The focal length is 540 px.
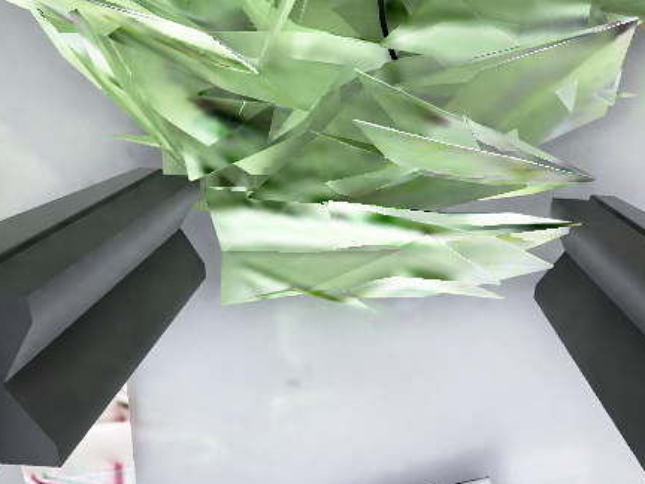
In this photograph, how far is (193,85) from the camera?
85 mm

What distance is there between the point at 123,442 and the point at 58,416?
0.277ft

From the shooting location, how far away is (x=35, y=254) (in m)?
0.07

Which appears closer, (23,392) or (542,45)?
(23,392)

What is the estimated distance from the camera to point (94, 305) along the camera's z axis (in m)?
0.08

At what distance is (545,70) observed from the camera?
0.273 ft

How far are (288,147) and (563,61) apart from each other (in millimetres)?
47

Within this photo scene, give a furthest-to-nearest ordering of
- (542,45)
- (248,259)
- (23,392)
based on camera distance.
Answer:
(248,259)
(542,45)
(23,392)

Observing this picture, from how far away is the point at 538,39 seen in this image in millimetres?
85

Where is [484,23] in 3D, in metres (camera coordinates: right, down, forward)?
(0.025, -0.033, 0.084)

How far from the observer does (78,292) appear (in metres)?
0.07

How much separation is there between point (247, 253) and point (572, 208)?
2.45 inches

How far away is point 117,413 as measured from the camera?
13.6cm

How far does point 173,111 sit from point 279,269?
3.6cm

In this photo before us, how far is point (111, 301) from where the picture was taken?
3.18 inches

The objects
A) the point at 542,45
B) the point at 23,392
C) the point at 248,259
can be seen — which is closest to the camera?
the point at 23,392

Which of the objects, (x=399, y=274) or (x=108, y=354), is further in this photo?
(x=399, y=274)

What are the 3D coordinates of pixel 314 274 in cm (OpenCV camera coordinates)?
(-0.1, 0.6, 10.6)

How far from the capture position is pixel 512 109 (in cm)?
8.8

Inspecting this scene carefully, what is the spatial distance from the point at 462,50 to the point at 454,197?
25 mm

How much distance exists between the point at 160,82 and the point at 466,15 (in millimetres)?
47

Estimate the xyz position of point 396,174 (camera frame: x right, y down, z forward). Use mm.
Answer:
(13, -11, 92)
